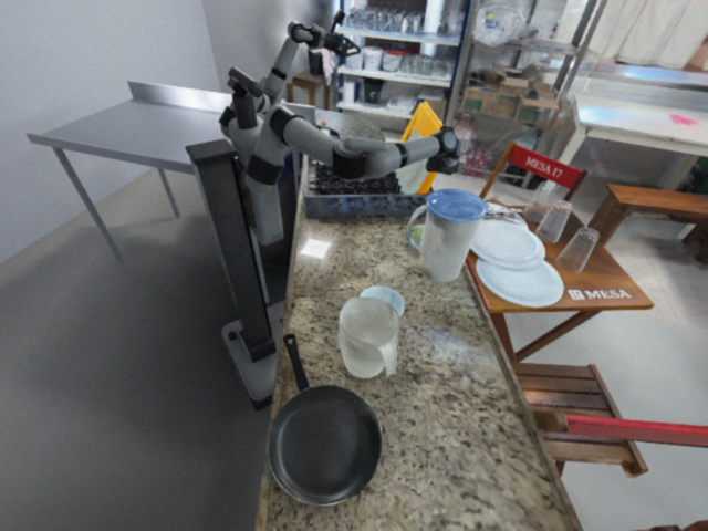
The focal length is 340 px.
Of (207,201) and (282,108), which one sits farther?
(207,201)

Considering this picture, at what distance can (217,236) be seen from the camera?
3.852 ft

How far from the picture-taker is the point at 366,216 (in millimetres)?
1324

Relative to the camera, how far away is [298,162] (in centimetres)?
214.9

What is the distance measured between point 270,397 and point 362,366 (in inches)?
40.72

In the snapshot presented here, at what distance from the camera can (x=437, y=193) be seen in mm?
994

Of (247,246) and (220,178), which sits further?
(247,246)

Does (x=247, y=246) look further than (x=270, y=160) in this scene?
Yes

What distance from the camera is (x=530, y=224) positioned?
1.334 meters

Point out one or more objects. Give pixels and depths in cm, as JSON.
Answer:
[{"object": "pitcher", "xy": [435, 253], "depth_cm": 100.9}, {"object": "translucent measuring jug", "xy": [378, 341], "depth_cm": 85.6}, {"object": "grey metal furniture", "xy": [165, 116], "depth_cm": 205.7}, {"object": "black frying pan", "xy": [323, 427], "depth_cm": 74.1}, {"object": "white plate", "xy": [506, 236], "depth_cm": 121.7}]

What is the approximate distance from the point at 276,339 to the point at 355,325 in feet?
3.365

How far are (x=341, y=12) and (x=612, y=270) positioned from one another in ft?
4.443

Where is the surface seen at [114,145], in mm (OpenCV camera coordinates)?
(-1222, -612, 1745)

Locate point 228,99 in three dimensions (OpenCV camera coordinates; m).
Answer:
(-0.761, -1.010, 2.074)

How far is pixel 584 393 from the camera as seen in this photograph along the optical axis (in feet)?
3.608

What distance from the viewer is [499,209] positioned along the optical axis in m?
1.370

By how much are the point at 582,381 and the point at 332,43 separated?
60.18 inches

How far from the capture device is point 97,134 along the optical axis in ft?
6.028
